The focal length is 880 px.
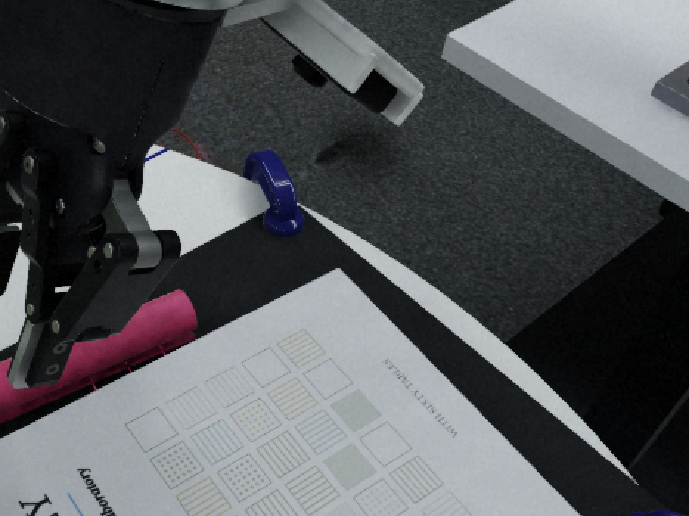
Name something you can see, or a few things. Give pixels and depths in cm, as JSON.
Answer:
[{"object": "white book", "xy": [351, 500], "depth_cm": 39.0}]

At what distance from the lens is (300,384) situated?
42.8 centimetres

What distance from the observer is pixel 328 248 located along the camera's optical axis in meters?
0.661

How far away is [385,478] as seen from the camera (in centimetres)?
40.1

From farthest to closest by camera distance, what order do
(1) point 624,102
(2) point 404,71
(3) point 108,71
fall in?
(1) point 624,102 > (2) point 404,71 > (3) point 108,71

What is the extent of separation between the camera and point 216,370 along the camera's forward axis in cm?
42.5

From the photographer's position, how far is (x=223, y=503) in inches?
14.90

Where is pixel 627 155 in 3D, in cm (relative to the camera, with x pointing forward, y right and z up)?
(77.1, 23.6, 8.5)

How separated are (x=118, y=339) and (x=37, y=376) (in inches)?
7.65

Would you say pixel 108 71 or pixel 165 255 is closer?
pixel 108 71

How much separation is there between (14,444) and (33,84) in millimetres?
179

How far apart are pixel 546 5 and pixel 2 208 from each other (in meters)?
0.686

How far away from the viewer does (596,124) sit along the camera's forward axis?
78.0 centimetres

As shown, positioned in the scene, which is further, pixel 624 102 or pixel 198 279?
pixel 624 102

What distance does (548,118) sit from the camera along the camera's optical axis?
81.1 cm

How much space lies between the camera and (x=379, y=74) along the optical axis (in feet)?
1.065

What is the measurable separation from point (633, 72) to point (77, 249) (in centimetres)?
64.8

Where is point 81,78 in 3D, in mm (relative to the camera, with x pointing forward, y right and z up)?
(277, -84, 57)
